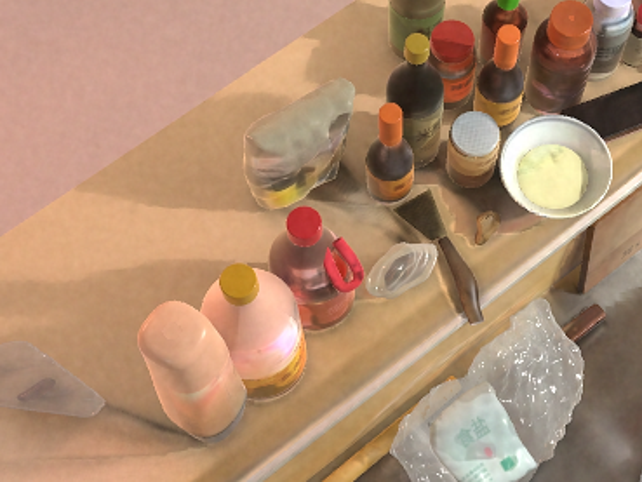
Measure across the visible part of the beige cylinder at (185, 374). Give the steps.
Real size ≈ 10.4 cm
Edge pixels: (155, 388), (229, 355)
Size in pixels = √((229 − 155)² + (388 − 355)²) = 81 px
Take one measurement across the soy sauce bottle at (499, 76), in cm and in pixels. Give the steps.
Real size ≈ 6.3 cm
Edge pixels: (480, 73), (523, 80)
Size in pixels = √((523 − 480)² + (80 − 73)²) = 44 px
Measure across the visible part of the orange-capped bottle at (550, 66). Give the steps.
Real size ≈ 8.9 cm
Edge pixels: (529, 61), (587, 76)
Size in pixels = √((587 − 529)² + (76 − 61)²) = 60 px
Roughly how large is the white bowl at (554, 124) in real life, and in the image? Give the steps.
Real size ≈ 16.4 cm
Edge pixels: (499, 167), (611, 167)
Size in pixels = 611 − 499 = 112 px
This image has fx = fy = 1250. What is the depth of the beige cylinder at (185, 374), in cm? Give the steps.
Depth = focal length × real size / size in pixels = 1250 × 10.4 / 81 = 160.5 cm
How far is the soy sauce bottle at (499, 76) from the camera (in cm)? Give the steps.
Depth = focal length × real size / size in pixels = 1250 × 6.3 / 44 = 179.0 cm
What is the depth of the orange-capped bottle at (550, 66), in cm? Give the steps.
Depth = focal length × real size / size in pixels = 1250 × 8.9 / 60 = 185.4 cm
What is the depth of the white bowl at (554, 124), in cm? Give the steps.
Depth = focal length × real size / size in pixels = 1250 × 16.4 / 112 = 183.0 cm
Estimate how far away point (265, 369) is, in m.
1.598
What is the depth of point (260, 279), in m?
1.524
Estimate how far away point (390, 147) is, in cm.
172.1
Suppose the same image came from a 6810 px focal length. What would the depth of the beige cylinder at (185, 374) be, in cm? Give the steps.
Depth = focal length × real size / size in pixels = 6810 × 10.4 / 81 = 874.4 cm
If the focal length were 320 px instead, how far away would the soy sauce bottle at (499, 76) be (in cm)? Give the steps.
Depth = focal length × real size / size in pixels = 320 × 6.3 / 44 = 45.8 cm
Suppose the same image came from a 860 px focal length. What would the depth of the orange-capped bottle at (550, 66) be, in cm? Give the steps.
Depth = focal length × real size / size in pixels = 860 × 8.9 / 60 = 127.6 cm
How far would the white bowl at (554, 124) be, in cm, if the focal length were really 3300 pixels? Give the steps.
Depth = focal length × real size / size in pixels = 3300 × 16.4 / 112 = 483.2 cm
